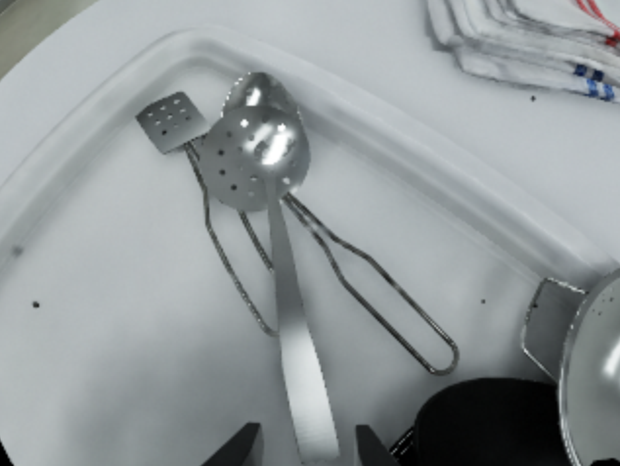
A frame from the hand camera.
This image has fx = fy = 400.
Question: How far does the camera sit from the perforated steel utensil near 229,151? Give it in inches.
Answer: Approximately 7.1 inches.

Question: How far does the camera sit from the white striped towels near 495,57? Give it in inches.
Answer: Approximately 8.4 inches.

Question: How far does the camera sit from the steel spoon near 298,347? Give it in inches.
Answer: Approximately 5.9 inches.

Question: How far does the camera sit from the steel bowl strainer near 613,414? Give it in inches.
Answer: Approximately 4.9 inches.

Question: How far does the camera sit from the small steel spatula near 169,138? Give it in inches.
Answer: Approximately 7.6 inches.

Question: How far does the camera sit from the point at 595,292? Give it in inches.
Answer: Approximately 4.5 inches.

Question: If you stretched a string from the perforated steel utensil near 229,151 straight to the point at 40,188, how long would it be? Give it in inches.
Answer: 4.2 inches

